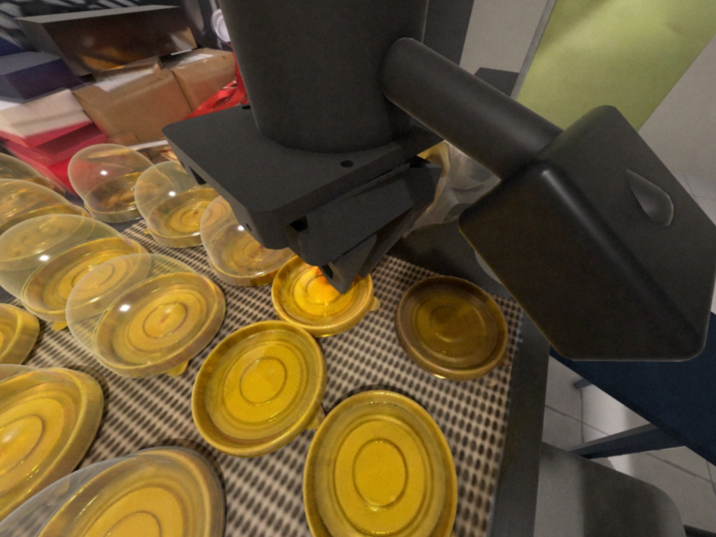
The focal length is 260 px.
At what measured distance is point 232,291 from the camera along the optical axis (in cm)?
18.5

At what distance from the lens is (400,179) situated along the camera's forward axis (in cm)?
9.6

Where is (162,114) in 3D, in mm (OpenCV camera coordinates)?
(-210, -167, 292)

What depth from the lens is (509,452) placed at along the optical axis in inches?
4.73

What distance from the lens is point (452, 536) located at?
0.330 ft

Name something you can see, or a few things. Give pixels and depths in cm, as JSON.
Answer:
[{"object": "clear dome", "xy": [162, 312], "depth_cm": 13.4}]

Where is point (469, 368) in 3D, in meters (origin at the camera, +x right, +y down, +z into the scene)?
(0.064, 0.057, 0.141)

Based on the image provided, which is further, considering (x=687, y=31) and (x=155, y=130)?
(x=155, y=130)

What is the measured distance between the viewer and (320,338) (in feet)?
0.53

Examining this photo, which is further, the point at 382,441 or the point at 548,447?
the point at 548,447

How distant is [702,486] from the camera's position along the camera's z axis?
0.60 metres

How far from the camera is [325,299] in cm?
17.1

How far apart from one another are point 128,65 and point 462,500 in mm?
430

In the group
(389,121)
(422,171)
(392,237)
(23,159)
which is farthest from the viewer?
(23,159)

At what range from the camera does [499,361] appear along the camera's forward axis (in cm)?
14.3

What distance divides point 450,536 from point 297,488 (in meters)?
0.07

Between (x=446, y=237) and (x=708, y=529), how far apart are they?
1048 mm

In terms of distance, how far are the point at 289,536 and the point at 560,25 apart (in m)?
0.36
